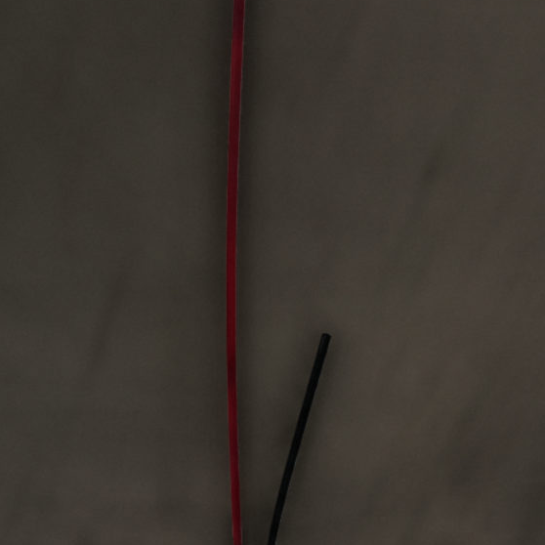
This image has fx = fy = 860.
**From this vantage point, how far off is point x=110, y=397?
1. 55 millimeters
2. 112 millimeters**
2

**how far point x=311, y=86 from point x=532, y=325
1. 21 millimeters
2. 11 millimeters
3. 80 millimeters
4. 41 millimeters**
4

**Looking at this photo, what's the depth of point x=87, y=269?
1. 34 millimeters
2. 60 millimeters
3. 105 millimeters**
3

